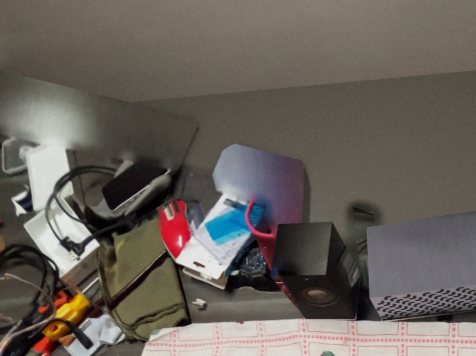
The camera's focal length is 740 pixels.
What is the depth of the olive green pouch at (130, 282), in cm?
137.4
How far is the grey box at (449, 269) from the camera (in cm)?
113.3
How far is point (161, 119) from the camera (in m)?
1.480
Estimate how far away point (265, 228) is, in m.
1.249
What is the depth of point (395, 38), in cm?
149.8
